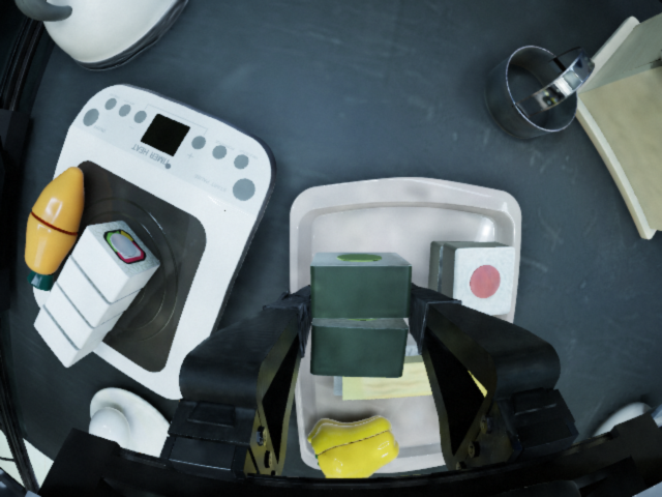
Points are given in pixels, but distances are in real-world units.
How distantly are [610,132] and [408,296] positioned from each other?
0.209 m

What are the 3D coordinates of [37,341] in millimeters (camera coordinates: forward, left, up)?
(235, 290, -92)

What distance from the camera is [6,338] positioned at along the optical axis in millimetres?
239

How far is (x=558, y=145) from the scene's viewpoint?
0.198m

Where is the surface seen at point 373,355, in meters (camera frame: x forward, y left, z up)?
(0.123, -0.016, -0.041)

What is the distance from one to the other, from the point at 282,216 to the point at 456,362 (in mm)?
140

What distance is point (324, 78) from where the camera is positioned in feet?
0.645

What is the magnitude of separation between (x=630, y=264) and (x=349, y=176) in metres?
0.254

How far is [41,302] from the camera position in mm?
191

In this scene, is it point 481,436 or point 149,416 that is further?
point 149,416

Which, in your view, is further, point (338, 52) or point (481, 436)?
point (338, 52)

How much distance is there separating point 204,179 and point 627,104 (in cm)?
26.8

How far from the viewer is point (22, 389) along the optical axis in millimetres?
248

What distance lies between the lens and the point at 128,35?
0.560ft

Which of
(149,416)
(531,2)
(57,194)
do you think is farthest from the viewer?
(149,416)

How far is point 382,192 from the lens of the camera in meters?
0.195

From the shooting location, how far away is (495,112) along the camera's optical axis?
18.8cm
